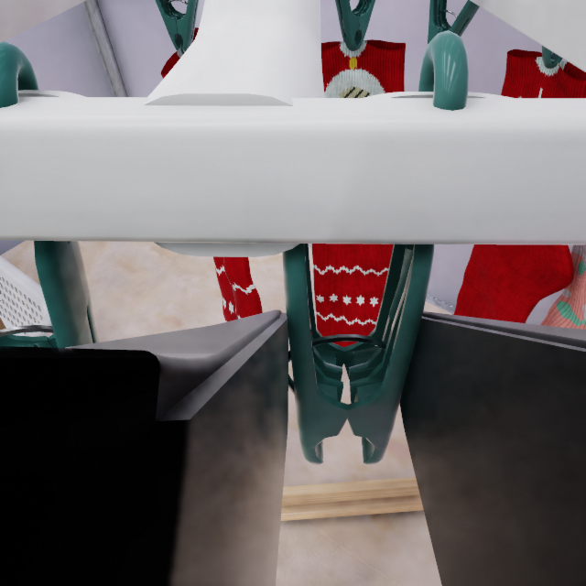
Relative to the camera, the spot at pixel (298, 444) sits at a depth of 0.582 m.
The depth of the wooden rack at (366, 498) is 0.500 m.
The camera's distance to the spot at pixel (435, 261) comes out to 0.683 m.
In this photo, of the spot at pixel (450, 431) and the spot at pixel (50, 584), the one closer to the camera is the spot at pixel (50, 584).
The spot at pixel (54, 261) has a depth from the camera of 0.071 m.
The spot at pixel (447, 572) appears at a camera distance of 0.067 m.
